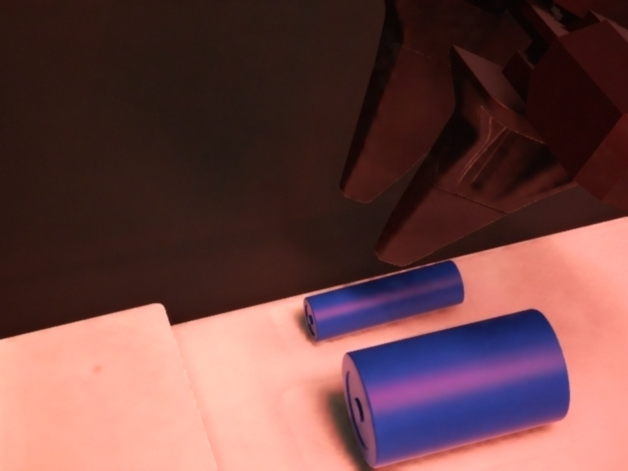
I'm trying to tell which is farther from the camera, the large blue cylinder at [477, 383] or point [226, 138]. point [226, 138]
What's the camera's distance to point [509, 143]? about 37.6cm
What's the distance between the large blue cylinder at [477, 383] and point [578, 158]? about 9.6cm
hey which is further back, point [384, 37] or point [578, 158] point [384, 37]
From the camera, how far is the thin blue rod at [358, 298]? about 43.2cm
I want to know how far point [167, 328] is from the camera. about 42.5cm
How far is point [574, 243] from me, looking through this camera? about 46.8cm
